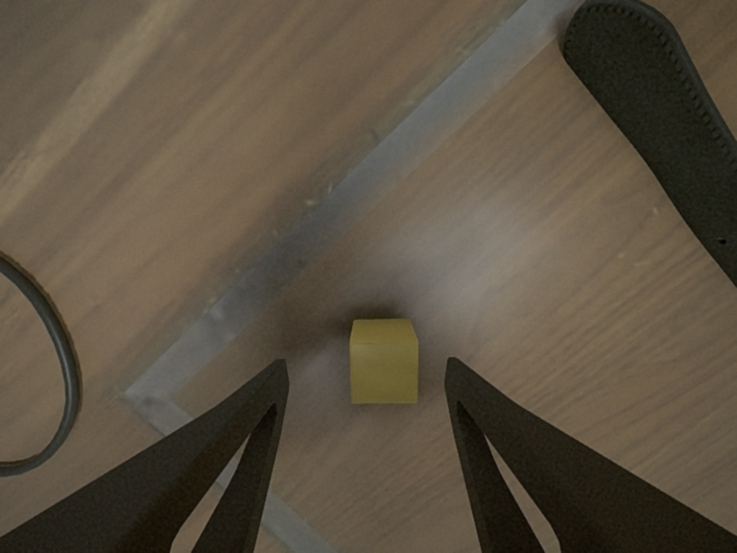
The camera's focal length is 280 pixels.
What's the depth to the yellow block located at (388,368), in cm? 10.9 centimetres
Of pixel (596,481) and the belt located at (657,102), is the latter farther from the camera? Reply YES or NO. YES
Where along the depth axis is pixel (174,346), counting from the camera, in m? 0.137 metres
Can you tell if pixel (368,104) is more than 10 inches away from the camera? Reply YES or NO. NO
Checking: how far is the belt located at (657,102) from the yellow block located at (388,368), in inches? 5.4 inches
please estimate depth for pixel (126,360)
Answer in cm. 13.9 centimetres
